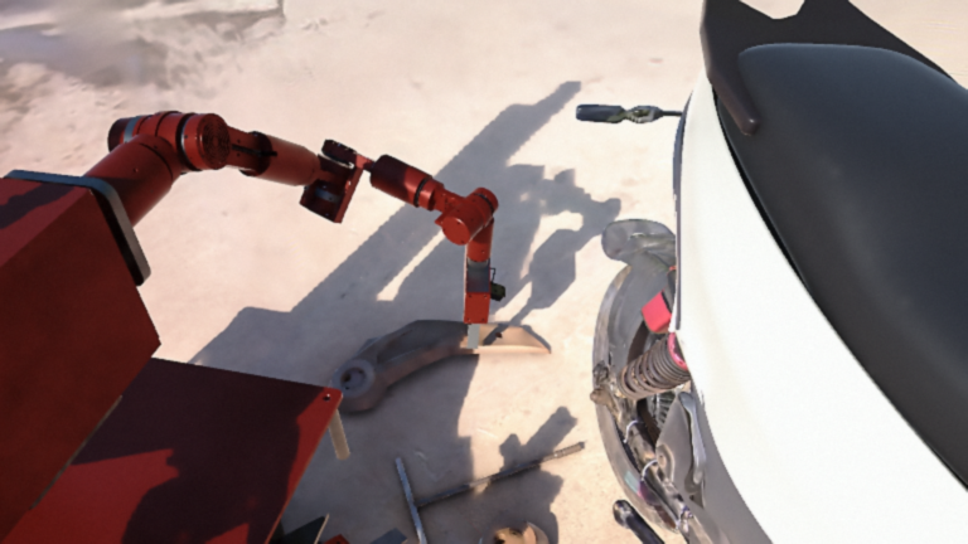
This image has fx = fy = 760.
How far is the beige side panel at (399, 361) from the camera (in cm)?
147.7
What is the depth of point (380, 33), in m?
2.885
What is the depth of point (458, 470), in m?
1.304
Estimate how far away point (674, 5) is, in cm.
288.2
